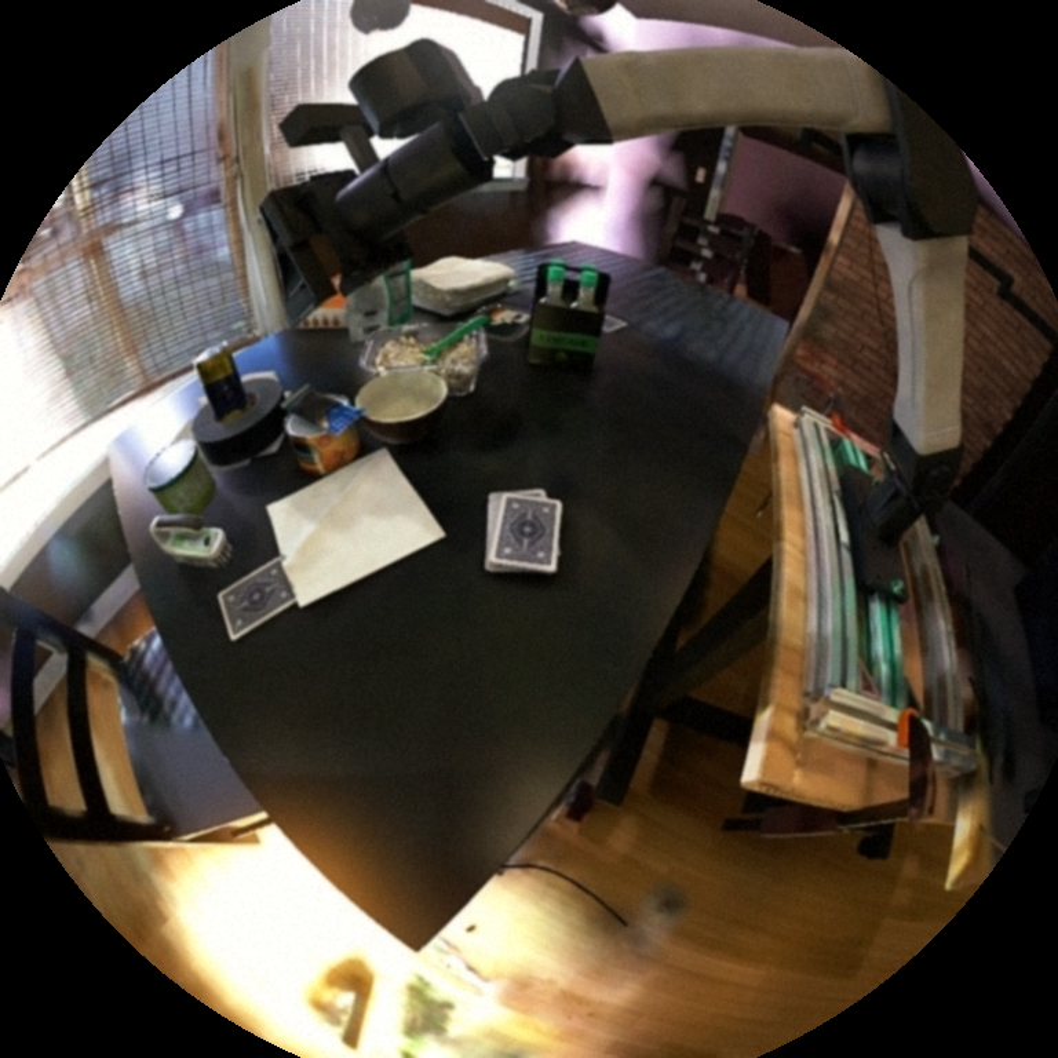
Find the true width of the playing card at pixel (529,525). -> approximately 0.062 metres
How far back from the lens is the playing card at pixel (529,525)? -> approximately 0.400 metres
From the camera, how far is the chair at pixel (160,754)? -> approximately 0.402 metres
How far away does the bowl sit from the point where this was shot? -> approximately 0.412 metres
